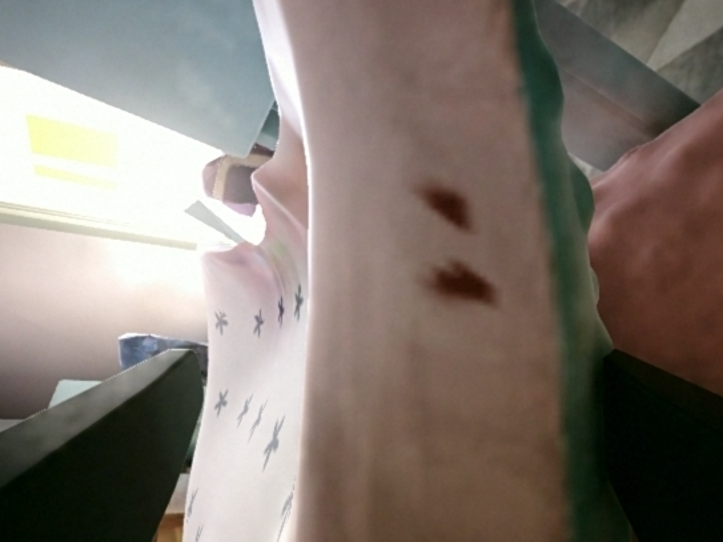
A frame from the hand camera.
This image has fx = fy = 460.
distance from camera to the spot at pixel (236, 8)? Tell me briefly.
Depth: 150 mm.
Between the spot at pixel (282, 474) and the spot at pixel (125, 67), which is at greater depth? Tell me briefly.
That would be the spot at pixel (125, 67).
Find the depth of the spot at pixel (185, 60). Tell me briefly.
I'd say 211 mm.
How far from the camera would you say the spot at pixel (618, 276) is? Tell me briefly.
Estimated at 117 mm.
